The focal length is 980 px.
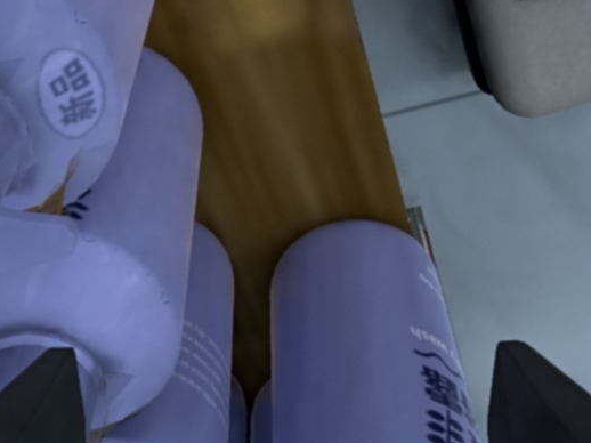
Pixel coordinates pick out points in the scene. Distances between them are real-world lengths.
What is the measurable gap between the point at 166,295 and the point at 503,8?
25.14 inches

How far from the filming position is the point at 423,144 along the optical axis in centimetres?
115.6

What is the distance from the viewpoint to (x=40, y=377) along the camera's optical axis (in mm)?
101

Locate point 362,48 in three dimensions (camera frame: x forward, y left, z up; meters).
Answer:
(0.415, -0.028, 0.074)

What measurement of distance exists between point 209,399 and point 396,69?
778 millimetres

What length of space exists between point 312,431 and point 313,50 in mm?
157

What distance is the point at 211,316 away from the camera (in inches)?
16.25

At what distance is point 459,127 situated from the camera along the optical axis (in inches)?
45.07

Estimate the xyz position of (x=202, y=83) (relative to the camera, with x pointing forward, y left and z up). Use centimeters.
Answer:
(42.2, 4.0, 6.0)

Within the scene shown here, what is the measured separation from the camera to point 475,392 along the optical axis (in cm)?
137.3

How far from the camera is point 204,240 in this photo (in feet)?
1.47

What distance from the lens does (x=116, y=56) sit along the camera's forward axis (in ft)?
0.86

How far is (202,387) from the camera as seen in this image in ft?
1.23

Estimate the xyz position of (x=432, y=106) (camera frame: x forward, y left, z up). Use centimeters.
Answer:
(112.9, -15.8, 13.2)

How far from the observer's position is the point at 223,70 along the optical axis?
419 millimetres
